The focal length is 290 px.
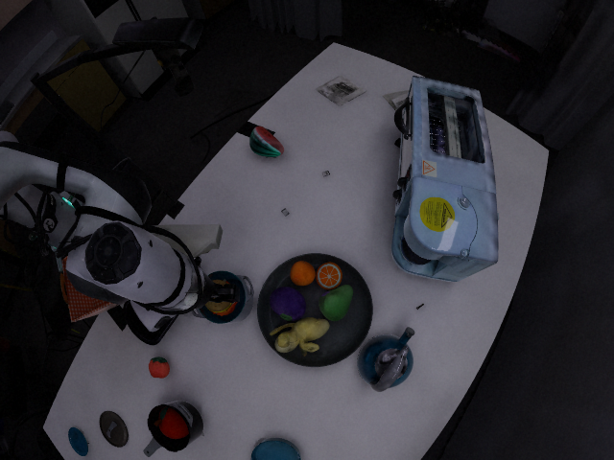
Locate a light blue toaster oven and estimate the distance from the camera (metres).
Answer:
(447, 245), 0.441 metres

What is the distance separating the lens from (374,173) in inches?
29.00

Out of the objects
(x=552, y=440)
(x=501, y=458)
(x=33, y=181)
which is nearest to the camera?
(x=33, y=181)

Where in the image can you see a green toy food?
(341, 295)

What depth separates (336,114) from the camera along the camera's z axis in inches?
32.28

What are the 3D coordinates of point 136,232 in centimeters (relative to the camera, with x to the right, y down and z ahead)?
(-18.1, 0.3, 26.7)

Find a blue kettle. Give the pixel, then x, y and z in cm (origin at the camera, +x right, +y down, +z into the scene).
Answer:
[390,379], at (15.0, 26.9, 44.9)

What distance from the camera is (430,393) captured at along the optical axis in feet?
1.751

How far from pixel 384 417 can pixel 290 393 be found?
0.719 ft

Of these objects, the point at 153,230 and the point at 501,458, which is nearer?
the point at 153,230

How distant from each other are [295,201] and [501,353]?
48.62 inches

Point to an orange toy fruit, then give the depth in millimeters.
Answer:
(297, 276), 610 millimeters

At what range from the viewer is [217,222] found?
724 mm

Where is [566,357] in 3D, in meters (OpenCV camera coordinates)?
(0.901, 0.444, 0.628)

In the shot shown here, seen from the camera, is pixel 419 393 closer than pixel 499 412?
Yes

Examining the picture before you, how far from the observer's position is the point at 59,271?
661 millimetres

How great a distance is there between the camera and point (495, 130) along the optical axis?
2.510 ft

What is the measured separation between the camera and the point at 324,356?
1.907 feet

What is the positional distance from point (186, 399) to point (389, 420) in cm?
48.0

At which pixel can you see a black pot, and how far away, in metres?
[195,426], 0.490 metres

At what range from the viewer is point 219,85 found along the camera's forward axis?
2.004 meters

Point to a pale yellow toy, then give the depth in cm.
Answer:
[303, 330], 55.0 cm

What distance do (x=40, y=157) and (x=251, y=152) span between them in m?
0.595
